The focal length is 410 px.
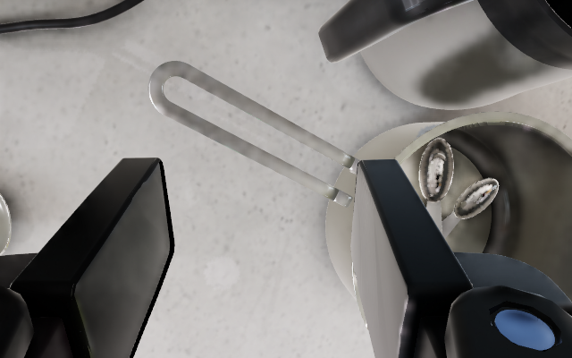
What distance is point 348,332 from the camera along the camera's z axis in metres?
0.35

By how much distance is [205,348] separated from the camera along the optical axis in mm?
337

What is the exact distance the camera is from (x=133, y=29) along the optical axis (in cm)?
30.3

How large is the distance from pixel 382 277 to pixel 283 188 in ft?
0.91

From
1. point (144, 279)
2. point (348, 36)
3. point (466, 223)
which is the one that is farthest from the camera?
point (466, 223)

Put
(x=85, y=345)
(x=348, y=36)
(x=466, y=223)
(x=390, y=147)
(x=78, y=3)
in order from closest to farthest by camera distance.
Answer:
(x=85, y=345) < (x=348, y=36) < (x=390, y=147) < (x=78, y=3) < (x=466, y=223)

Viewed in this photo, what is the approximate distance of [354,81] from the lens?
1.090 ft

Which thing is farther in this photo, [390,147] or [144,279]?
[390,147]

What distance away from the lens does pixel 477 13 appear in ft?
0.66

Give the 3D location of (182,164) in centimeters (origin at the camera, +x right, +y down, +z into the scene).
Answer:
(-8.0, -1.1, 31.9)

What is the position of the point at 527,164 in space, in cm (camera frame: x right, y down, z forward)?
(17.8, -1.1, 30.3)

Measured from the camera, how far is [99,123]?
1.006 ft

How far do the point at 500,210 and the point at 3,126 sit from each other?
396 mm

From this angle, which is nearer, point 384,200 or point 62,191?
point 384,200

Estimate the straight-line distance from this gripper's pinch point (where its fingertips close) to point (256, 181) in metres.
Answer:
0.25

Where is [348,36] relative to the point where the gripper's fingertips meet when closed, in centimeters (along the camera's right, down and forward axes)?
(3.9, -8.4, 14.6)

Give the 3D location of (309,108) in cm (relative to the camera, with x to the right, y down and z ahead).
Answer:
(1.9, -5.6, 32.9)

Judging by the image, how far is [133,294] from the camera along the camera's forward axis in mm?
63

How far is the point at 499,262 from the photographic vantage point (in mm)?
52

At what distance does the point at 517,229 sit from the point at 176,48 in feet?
1.01

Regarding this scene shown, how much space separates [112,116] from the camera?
307mm

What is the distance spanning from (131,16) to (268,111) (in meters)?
0.16

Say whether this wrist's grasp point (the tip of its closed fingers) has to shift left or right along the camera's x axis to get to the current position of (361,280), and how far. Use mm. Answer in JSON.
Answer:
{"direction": "right", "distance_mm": 18}

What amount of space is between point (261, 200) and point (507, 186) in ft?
0.67

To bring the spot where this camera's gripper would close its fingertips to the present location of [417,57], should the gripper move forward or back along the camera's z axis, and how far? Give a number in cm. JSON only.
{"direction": "forward", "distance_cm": 17.6}

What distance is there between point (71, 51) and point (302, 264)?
0.784 feet

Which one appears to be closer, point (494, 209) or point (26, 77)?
point (26, 77)
